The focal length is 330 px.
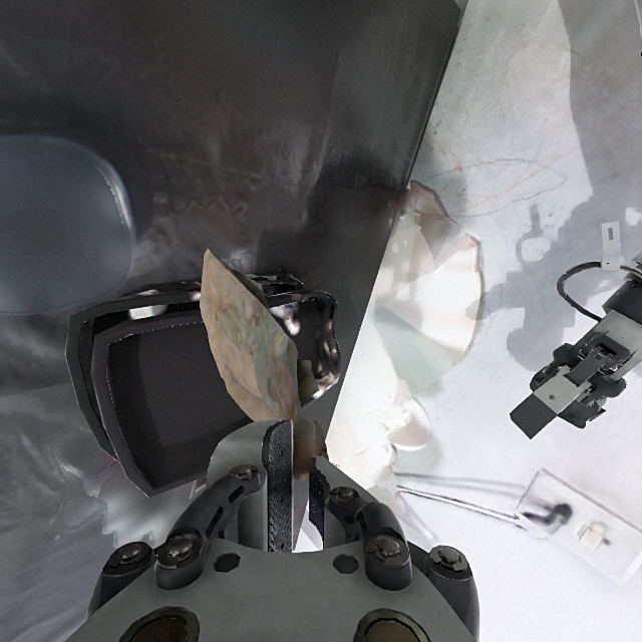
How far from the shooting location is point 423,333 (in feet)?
1.839

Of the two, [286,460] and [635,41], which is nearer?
[286,460]

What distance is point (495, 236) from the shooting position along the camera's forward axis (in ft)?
1.559

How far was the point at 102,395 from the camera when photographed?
0.897 ft

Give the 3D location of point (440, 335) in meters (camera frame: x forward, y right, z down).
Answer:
(0.540, 0.195, 0.024)

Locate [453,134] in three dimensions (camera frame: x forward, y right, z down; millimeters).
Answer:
(505, 202, -283)

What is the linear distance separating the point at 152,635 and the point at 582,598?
0.609m

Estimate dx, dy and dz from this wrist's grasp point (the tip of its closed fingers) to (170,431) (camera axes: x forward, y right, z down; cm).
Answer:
(18.0, -14.4, 4.3)

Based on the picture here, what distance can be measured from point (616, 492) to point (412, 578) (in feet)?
1.633

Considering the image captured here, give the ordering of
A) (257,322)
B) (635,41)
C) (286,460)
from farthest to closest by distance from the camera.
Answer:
(635,41) > (257,322) > (286,460)

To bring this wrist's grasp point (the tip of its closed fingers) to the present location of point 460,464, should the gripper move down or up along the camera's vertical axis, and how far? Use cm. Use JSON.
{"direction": "down", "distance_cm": 16.1}

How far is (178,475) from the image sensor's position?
12.70 inches

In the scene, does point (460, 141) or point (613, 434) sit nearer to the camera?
point (613, 434)

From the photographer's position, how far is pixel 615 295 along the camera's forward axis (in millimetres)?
271

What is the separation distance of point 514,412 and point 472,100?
0.456 metres

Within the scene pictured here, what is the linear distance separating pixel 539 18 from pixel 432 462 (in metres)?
0.647

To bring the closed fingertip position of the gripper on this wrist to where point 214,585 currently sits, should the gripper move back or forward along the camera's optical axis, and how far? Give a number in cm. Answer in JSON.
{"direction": "back", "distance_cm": 8.9}

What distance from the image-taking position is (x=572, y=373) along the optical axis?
0.246 m

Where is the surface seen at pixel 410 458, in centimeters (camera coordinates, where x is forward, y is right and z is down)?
(59.3, 16.0, 24.6)

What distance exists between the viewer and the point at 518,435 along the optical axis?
0.471 metres

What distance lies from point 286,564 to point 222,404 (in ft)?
1.040

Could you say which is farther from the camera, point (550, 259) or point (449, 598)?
point (550, 259)

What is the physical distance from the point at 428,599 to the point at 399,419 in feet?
1.863

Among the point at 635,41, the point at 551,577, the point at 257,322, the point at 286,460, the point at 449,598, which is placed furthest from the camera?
the point at 551,577

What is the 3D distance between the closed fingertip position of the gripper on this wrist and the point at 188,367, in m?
0.229

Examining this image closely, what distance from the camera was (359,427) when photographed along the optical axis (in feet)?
2.197

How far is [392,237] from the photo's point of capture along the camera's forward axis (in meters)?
0.589
